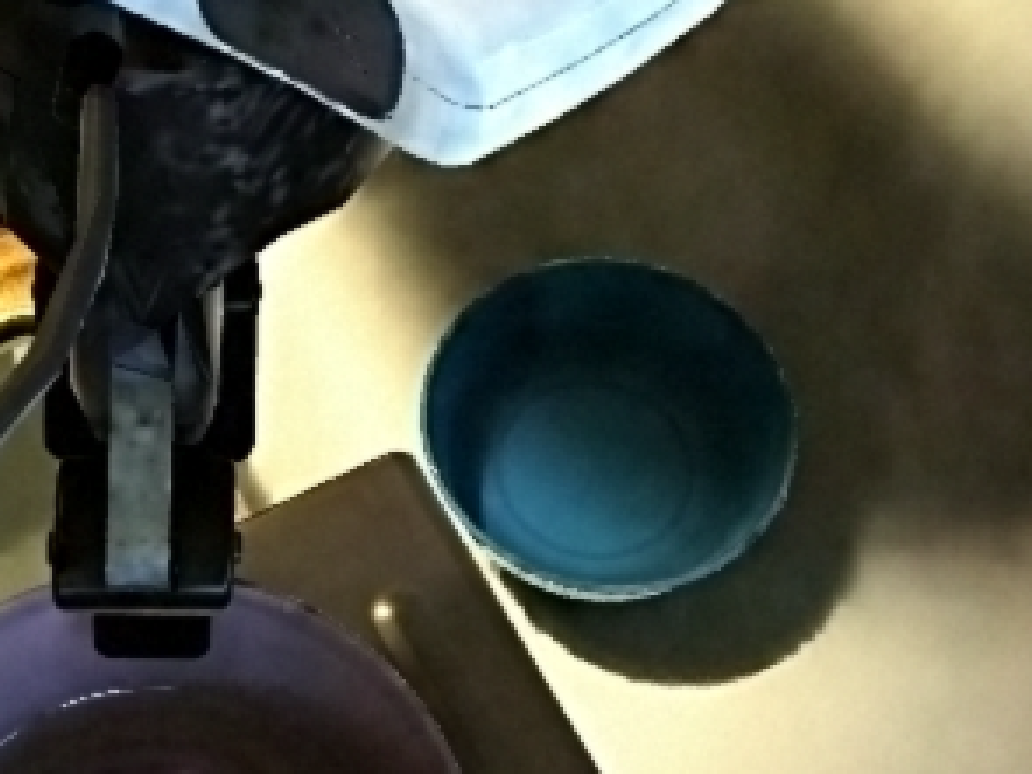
Can I get the width of the teal bowl seen at (592, 411) (cm)? Leave out the unit.
Answer: 11.3
Distance of the teal bowl seen at (592, 411) from the lens (cm)? Leave out the unit.
Answer: 82.9
